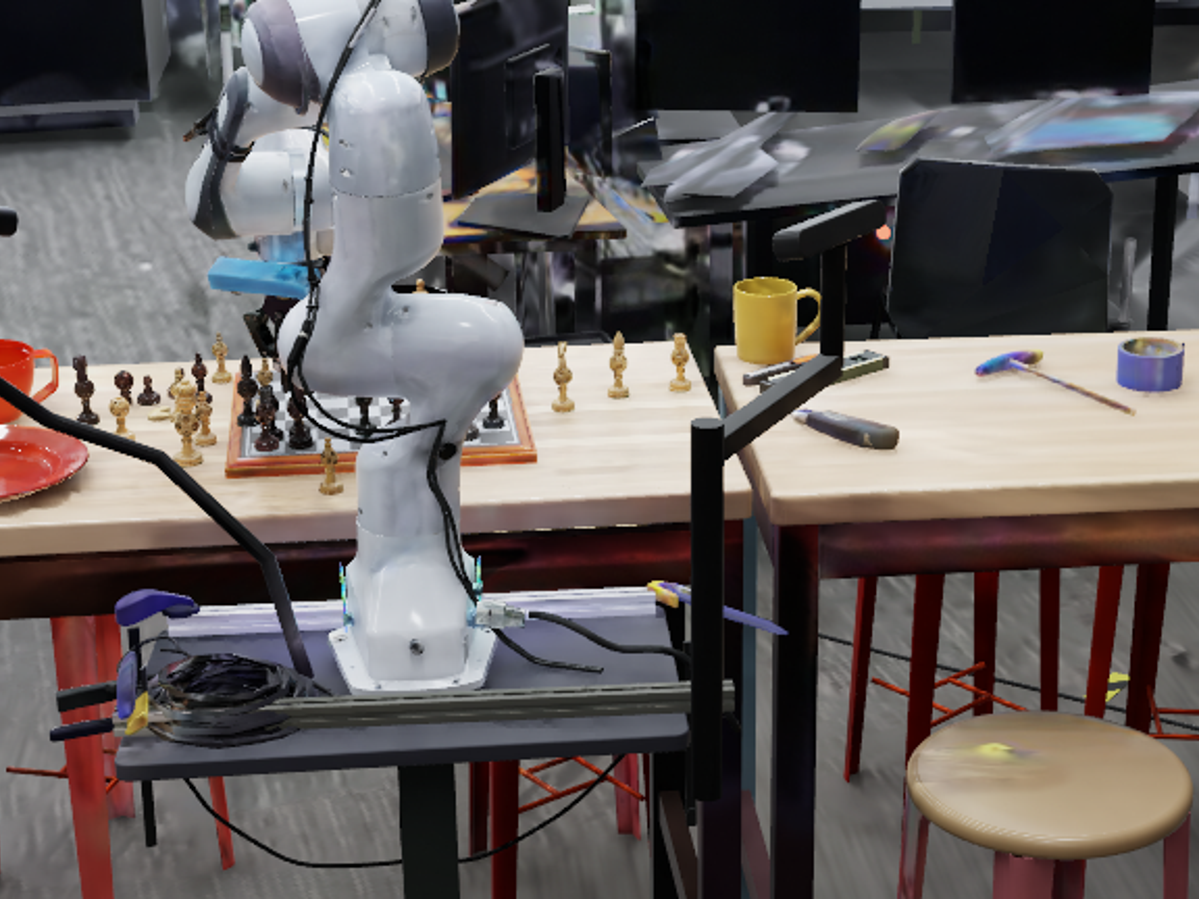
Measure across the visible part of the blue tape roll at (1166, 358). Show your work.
Actual span ≈ 9.1 cm
Edges: (1115, 365), (1184, 365)
Span in the image = 1184 − 1115 = 69 px
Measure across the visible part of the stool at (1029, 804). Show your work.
Actual span ≈ 33.1 cm
Edges: (906, 804), (1192, 804)
Span in the image = 1192 − 906 = 286 px
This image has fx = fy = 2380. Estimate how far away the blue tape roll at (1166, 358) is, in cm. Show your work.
Distance from the camera = focal length × actual span / span in the image = 2380 × 9.1 / 69 = 313.9 cm
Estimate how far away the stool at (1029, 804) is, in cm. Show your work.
Distance from the camera = focal length × actual span / span in the image = 2380 × 33.1 / 286 = 275.4 cm
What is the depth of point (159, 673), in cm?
245.8
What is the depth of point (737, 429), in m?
2.261
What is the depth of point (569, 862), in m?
3.960
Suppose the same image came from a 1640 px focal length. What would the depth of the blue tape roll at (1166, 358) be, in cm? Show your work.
Distance from the camera = focal length × actual span / span in the image = 1640 × 9.1 / 69 = 216.3 cm
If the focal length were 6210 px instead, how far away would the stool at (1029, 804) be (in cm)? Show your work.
Distance from the camera = focal length × actual span / span in the image = 6210 × 33.1 / 286 = 718.7 cm
